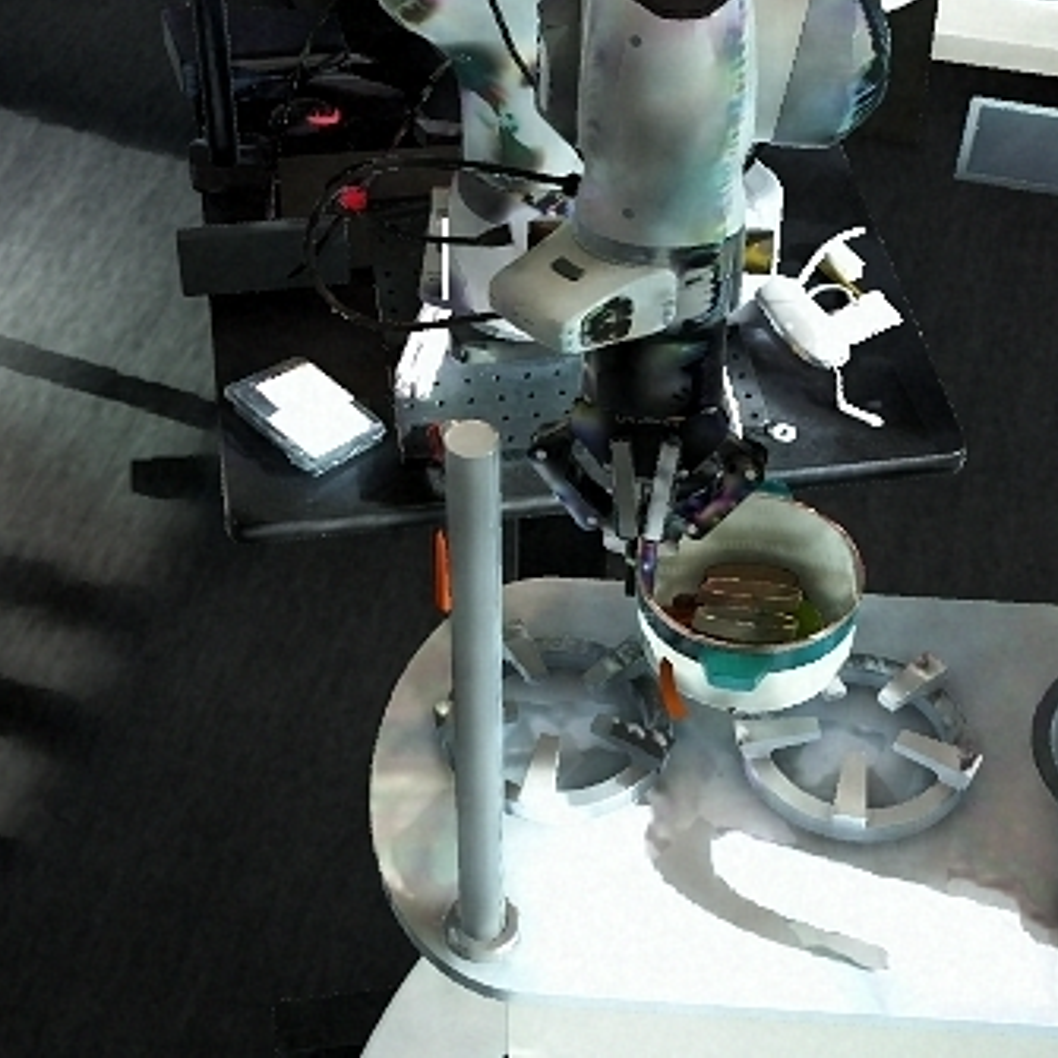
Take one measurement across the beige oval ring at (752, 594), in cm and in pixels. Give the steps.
Actual span ≈ 5.7 cm
Endpoints: (698, 589), (800, 600)
Apparent span = √((800 - 698)² + (600 - 589)²) = 103 px
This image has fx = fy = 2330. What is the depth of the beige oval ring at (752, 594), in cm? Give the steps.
Depth = focal length × actual span / apparent span = 2330 × 5.7 / 103 = 128.9 cm
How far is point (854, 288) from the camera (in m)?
2.038
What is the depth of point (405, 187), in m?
2.138
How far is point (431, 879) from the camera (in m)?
1.260
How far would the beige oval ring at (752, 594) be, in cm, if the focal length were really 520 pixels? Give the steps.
Depth = focal length × actual span / apparent span = 520 × 5.7 / 103 = 28.8 cm
